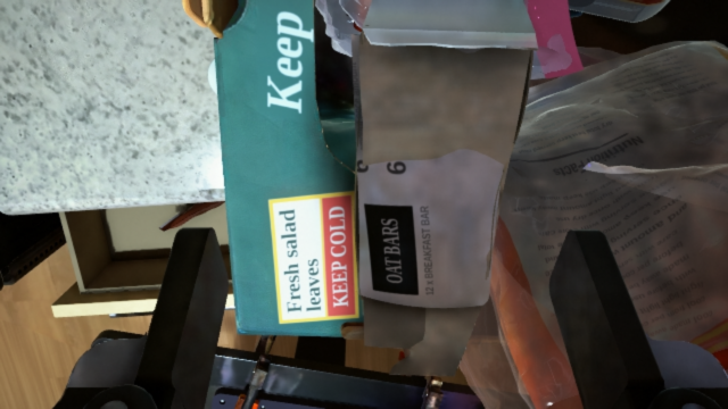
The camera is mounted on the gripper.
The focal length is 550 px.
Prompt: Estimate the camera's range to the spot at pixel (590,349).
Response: Approx. 10.9 centimeters.

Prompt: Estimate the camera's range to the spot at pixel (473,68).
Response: Approx. 17.1 centimeters.

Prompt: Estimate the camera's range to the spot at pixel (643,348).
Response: Approx. 9.7 centimeters.

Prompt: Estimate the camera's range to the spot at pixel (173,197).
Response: Approx. 60.1 centimeters.

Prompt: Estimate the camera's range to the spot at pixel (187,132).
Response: Approx. 57.7 centimeters.

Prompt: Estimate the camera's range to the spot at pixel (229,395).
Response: Approx. 68.2 centimeters.

